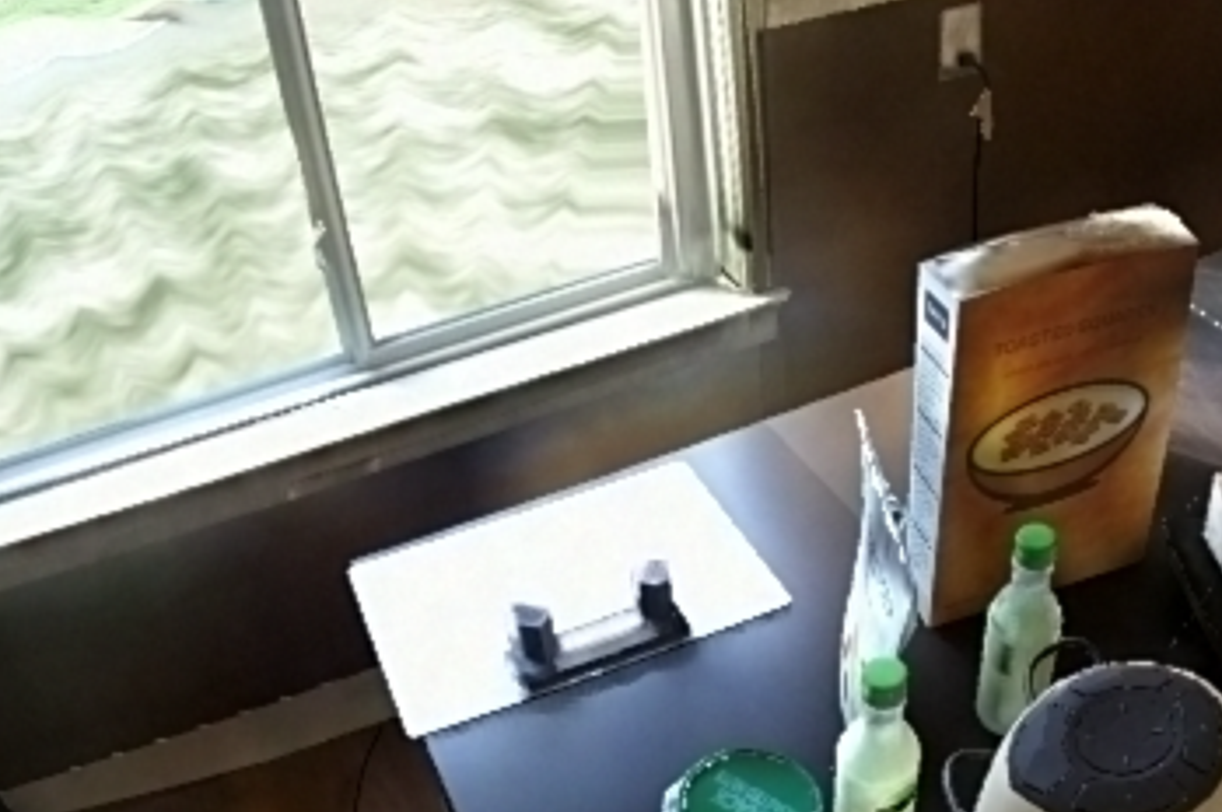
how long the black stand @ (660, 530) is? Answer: Around 0.300 m.
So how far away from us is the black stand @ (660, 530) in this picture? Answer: Around 1.028 m.
